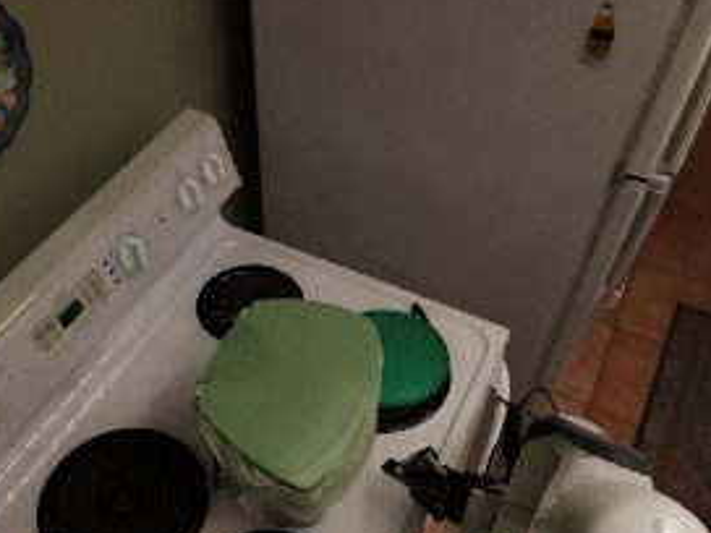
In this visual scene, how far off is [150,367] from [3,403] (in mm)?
287

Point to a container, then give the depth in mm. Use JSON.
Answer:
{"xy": [304, 502], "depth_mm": 865}

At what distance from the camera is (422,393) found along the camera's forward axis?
117.0 cm

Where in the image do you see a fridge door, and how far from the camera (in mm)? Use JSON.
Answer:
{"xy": [610, 226], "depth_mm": 1353}

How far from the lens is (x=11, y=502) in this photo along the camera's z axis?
3.335 ft

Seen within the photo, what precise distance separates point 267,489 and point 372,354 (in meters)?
0.23

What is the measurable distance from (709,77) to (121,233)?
89.0cm

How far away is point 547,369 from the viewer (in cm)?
165.2

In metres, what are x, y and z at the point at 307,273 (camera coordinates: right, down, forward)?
(-0.095, 0.016, 1.376)

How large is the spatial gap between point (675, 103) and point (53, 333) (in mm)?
970

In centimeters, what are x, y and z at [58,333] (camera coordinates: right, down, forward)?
(-42.4, 9.6, 102.0)

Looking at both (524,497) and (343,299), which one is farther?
(343,299)

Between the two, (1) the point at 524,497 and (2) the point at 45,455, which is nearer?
(1) the point at 524,497

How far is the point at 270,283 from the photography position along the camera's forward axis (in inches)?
52.67

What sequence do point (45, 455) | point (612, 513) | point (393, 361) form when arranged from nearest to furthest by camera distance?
1. point (612, 513)
2. point (45, 455)
3. point (393, 361)

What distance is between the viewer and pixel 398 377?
118.1 centimetres

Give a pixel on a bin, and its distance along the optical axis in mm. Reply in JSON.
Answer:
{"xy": [317, 367], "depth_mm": 943}

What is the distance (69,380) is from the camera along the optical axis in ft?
3.74

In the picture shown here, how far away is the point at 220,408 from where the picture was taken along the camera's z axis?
88.0 centimetres

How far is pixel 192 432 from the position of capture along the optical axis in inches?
44.11
